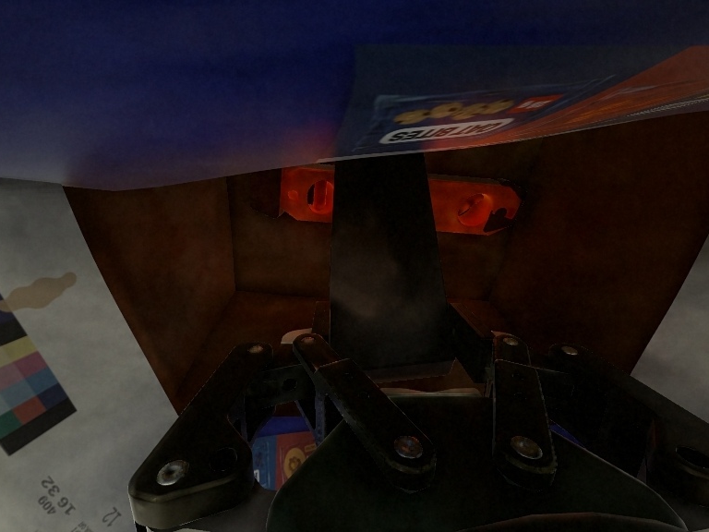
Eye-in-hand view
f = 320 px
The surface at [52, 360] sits 8.1 centimeters from the camera.
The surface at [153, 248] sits 15.7 centimeters from the camera.
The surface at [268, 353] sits 10.7 centimeters from the camera.
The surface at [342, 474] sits 6.8 centimeters from the camera.
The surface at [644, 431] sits 9.0 centimeters from the camera.
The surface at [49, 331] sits 8.1 centimeters from the camera.
